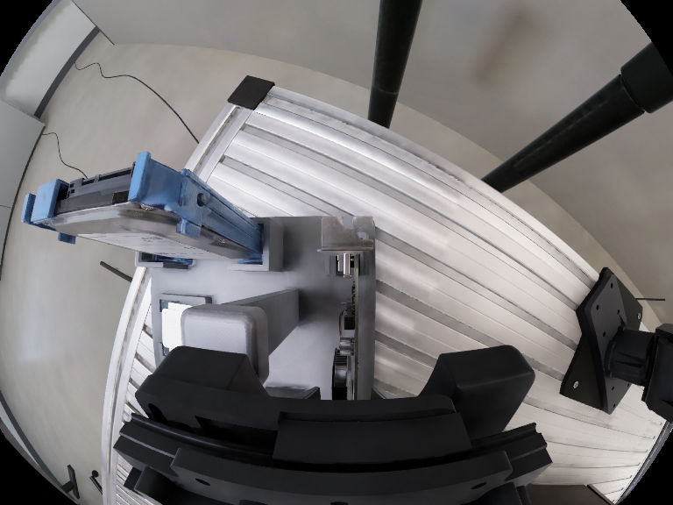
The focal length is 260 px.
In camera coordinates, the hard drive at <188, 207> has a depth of 8.8 cm.
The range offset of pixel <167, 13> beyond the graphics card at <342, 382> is 58.6 cm.
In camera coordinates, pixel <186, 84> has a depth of 97.6 cm.
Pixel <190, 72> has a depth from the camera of 98.3 cm.
